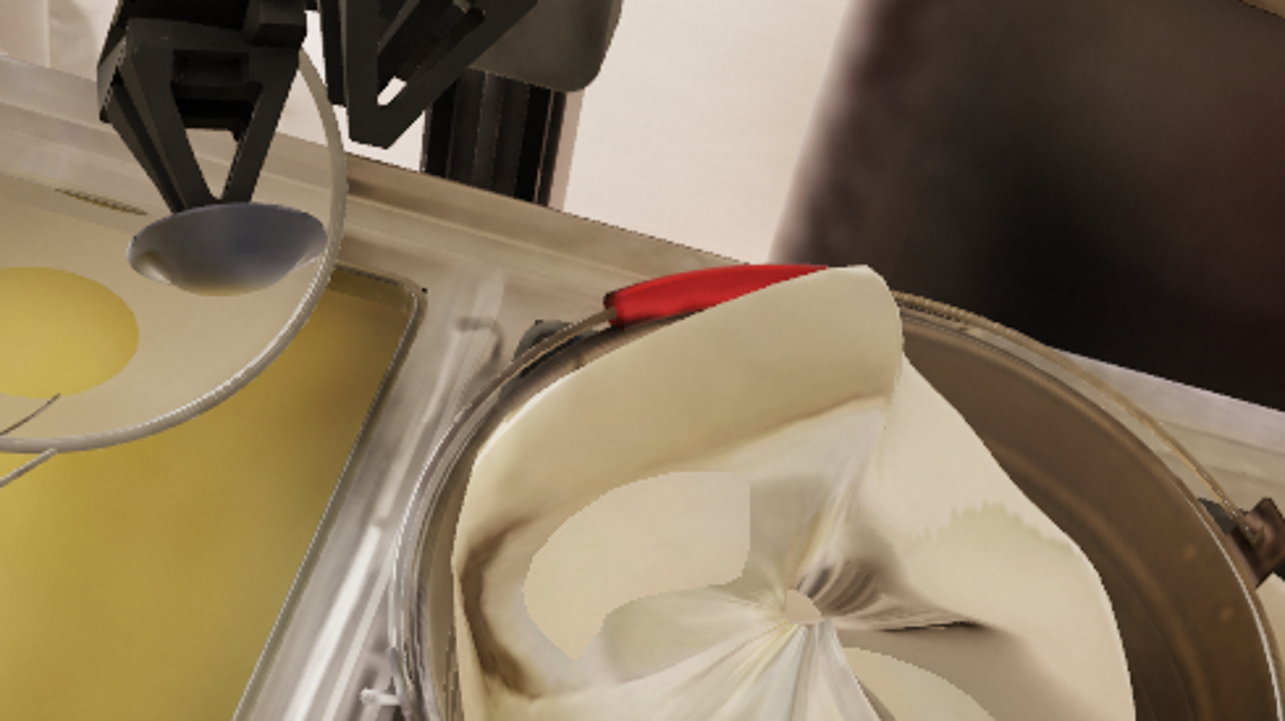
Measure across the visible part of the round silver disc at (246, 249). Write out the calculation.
Physical span ≈ 7.5 cm
Edge pixels: (129, 249), (324, 249)
Apparent span = 324 - 129 = 195 px
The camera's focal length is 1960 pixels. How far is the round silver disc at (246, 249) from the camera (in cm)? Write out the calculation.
Depth = focal length × physical span / apparent span = 1960 × 7.5 / 195 = 75.4 cm
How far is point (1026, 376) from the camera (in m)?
0.80
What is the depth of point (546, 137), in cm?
141.6
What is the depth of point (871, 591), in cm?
69.9
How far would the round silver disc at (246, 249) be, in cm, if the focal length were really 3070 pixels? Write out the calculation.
Depth = focal length × physical span / apparent span = 3070 × 7.5 / 195 = 118.1 cm
